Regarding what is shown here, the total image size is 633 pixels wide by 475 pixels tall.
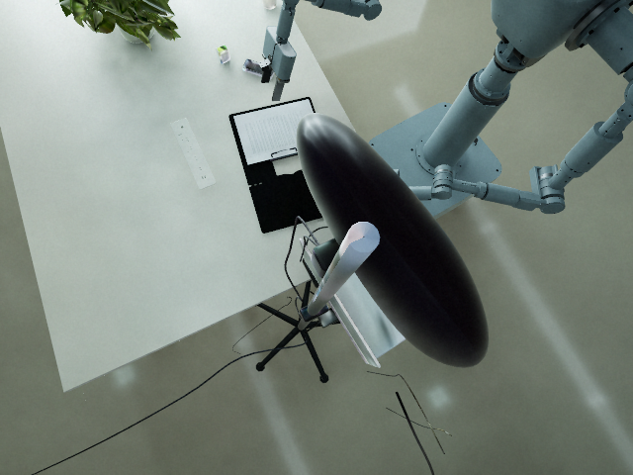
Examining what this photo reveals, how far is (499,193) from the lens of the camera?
45.35 inches

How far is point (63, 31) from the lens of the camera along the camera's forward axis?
156.0cm

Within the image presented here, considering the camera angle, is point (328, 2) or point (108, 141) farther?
point (108, 141)

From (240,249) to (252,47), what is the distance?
0.857 m

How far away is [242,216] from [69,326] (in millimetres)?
641

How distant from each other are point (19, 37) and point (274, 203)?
4.012ft

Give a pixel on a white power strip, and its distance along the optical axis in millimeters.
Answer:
(204,176), 1408 millimeters

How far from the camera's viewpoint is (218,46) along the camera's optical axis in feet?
5.205

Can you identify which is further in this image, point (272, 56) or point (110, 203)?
point (110, 203)

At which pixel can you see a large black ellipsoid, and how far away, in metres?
(449, 306), 0.541 metres

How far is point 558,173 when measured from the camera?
1144 millimetres

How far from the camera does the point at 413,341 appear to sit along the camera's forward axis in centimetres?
68.7

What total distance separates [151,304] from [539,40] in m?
1.370

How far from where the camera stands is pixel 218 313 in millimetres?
1270

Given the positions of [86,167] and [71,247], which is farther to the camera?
[86,167]

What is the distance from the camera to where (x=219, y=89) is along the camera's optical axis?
1.525 m

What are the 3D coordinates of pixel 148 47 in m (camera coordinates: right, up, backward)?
(-0.642, 0.729, -1.501)

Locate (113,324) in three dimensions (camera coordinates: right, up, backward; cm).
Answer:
(-64.2, -27.4, -123.9)

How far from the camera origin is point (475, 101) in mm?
1472

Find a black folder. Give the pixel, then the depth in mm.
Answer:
(278, 198), 1400 mm
